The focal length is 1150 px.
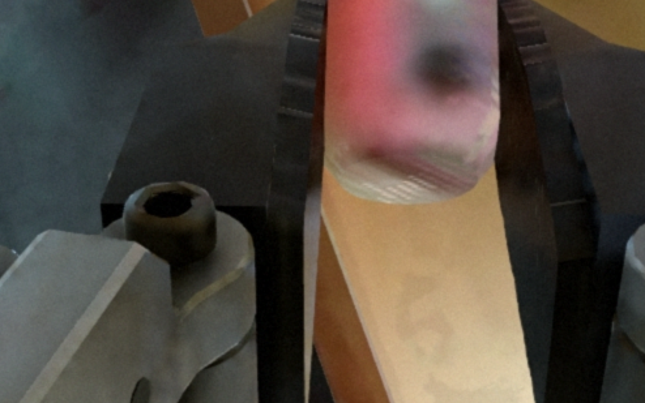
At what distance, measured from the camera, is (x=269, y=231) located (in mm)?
77

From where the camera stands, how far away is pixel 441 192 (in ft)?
0.402

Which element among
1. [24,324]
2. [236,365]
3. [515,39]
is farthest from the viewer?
[515,39]

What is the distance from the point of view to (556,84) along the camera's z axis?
0.093 metres

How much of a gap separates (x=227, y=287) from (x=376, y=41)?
0.165ft

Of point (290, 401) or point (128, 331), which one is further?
point (290, 401)

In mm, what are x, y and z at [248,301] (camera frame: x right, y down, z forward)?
(-4, 6, 71)

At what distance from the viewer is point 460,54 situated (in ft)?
0.367

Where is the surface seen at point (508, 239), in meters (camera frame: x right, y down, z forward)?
(0.017, 0.003, 0.106)

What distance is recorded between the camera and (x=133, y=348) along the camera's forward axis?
0.058 metres

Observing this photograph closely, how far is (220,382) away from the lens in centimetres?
7.2

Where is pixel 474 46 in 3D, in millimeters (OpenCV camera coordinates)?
(15, -15, 113)

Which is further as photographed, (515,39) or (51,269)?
(515,39)

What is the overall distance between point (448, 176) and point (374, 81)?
1.4 cm

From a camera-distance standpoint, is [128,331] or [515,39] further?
[515,39]

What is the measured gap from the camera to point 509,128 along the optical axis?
106 millimetres

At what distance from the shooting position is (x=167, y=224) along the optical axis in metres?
0.067

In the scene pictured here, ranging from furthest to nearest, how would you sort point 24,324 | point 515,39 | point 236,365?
point 515,39, point 236,365, point 24,324

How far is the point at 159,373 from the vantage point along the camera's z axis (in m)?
0.063

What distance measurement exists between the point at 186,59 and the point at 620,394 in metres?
0.045

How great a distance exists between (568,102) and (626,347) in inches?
0.98
